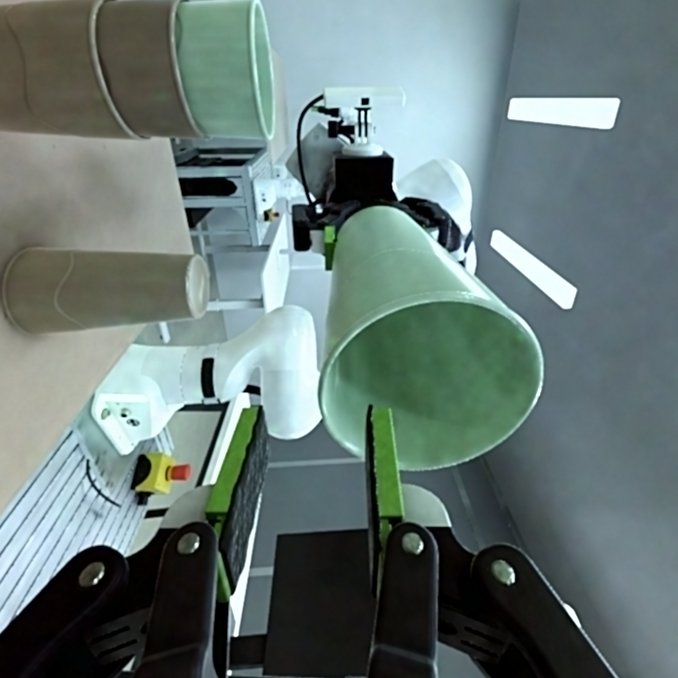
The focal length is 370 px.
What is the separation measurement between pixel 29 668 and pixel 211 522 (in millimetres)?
36

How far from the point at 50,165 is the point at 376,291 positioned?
439mm

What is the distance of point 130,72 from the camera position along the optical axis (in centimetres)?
20.6

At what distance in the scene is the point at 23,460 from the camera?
0.385 m

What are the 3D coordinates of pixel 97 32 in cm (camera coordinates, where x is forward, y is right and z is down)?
(19.8, -14.5, -18.6)

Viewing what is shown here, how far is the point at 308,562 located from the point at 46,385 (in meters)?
1.064

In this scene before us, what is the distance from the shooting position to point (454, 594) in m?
0.089

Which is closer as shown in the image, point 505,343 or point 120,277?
point 505,343

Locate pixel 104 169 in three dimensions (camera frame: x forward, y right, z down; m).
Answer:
(0.473, -0.314, -0.234)

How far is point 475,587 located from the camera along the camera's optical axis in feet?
0.286

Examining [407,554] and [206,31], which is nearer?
[407,554]

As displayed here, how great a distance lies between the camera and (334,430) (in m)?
0.160

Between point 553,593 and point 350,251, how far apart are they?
15.7 cm

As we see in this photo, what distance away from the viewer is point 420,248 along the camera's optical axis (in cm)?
17.0

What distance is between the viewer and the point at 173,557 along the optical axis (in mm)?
92

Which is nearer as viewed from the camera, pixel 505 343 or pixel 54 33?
pixel 505 343

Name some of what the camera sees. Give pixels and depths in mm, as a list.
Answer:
- emergency stop button (152,474): 861 mm
- brown cup (1,50): 201 mm
- green cup (442,381): 206 mm

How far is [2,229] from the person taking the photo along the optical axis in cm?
33.3
